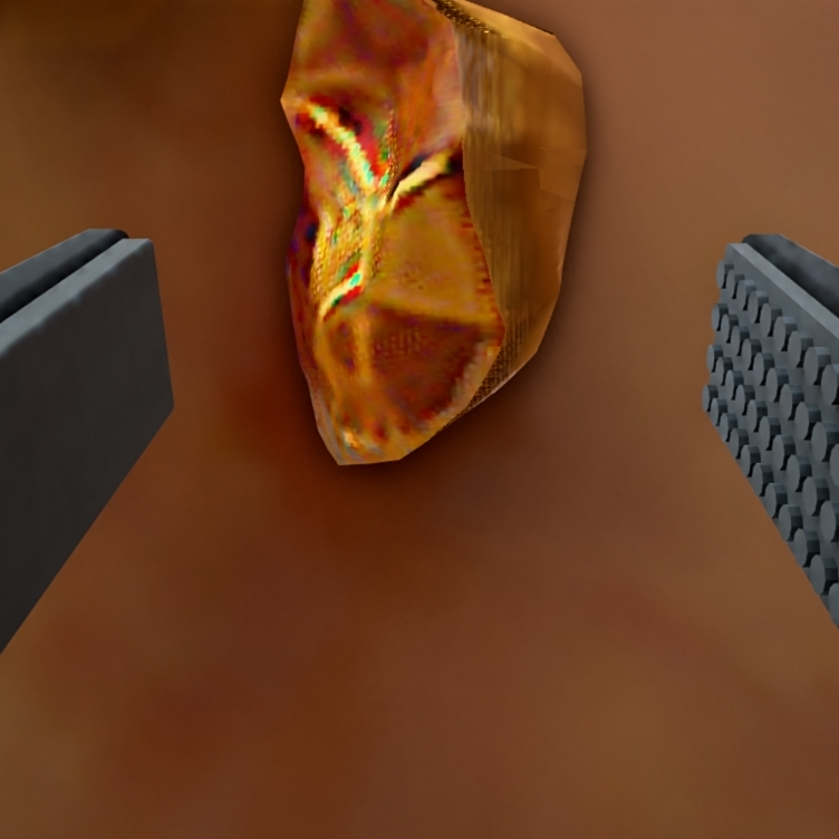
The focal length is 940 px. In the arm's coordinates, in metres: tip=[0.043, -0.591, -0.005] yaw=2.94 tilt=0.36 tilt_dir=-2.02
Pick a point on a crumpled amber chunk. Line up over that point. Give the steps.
Crumpled amber chunk: at (485, 137)
Where the gripper would land: (411, 330)
Offset right in the picture: about 0.013 m
Offset up in the picture: about 0.035 m
Picture right, in the arm's axes = (cos(yaw), sin(yaw)) = (cos(2.94), sin(2.94)) = (-0.980, 0.200)
Picture up, in the arm's axes = (-sin(yaw), cos(yaw)) = (-0.200, -0.980)
Move = offset right * picture right + offset up * picture up = 0.013 * (-0.980, 0.200) + 0.035 * (-0.200, -0.980) = (-0.020, -0.032) m
New position = tip + move = (0.043, -0.591) + (-0.020, -0.032) = (0.023, -0.623) m
Distance to move = sqrt((-0.020)^2 + (-0.032)^2) = 0.038 m
Lined up before moving (within 0.02 m)? 0.038 >= 0.02, so no
